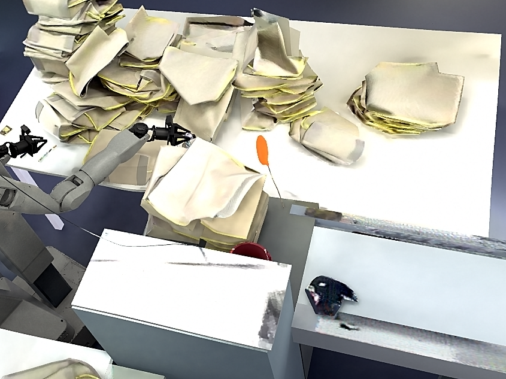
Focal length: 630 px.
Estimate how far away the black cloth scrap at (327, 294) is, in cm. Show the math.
Real size ~ 15.1 cm
Endpoints: (311, 304), (346, 284)
Size in the image = sqrt((346 - 311)**2 + (304 - 284)**2) = 40 px
Depth = focal length * real size / size in the image = 630 * 15.1 / 40 = 237.8 cm
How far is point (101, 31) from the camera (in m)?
3.07
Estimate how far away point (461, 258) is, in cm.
237.6
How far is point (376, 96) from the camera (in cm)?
280.7
